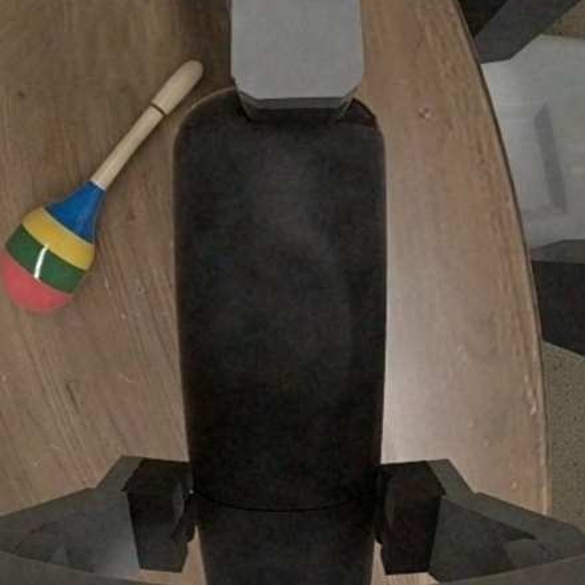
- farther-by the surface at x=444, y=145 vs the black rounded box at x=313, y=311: 20 centimetres
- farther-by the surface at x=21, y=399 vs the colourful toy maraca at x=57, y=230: 6 centimetres
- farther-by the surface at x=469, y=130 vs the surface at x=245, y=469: 20 centimetres
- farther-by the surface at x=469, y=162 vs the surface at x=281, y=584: 20 centimetres
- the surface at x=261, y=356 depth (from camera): 8 centimetres
